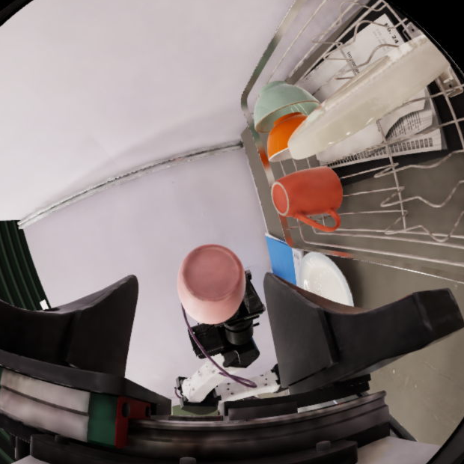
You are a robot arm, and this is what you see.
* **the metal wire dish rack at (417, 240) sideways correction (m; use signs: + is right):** 0.24
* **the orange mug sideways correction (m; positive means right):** 0.16
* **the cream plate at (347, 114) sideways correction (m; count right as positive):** 0.08
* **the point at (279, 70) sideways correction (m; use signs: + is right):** 0.15
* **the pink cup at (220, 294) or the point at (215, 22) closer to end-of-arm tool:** pink cup at (220, 294)
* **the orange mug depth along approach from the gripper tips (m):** 0.18
